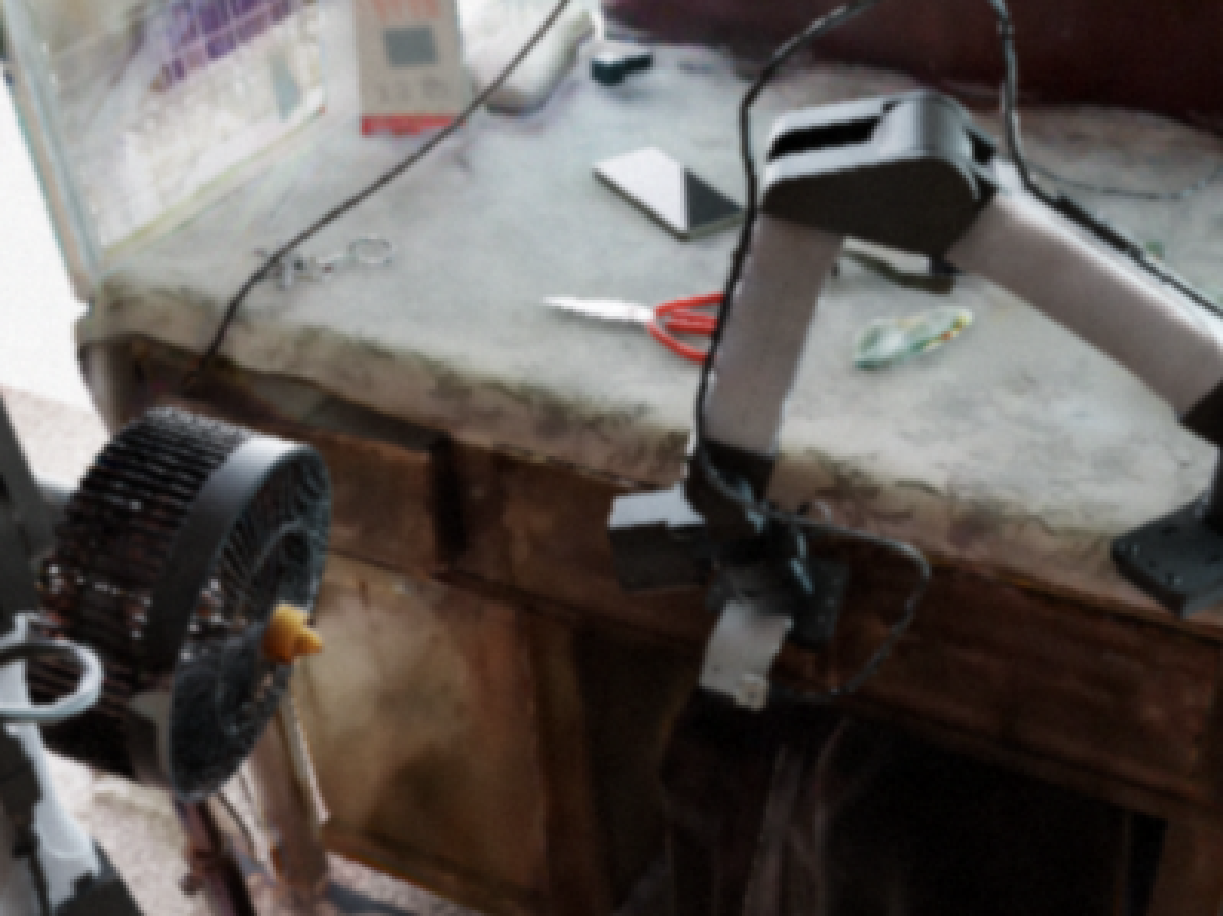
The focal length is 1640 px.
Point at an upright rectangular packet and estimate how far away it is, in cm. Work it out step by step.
Location: (427, 56)
Opposite edges: (356, 52), (462, 45)
Size in pixels = √((462 − 356)² + (52 − 45)²) = 106 px
Real size ≈ 11.0 cm
Depth = focal length × real size / size in pixels = 1640 × 11.0 / 106 = 170.2 cm
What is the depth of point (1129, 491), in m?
1.20
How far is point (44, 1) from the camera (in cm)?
146.8
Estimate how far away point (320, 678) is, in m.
1.79
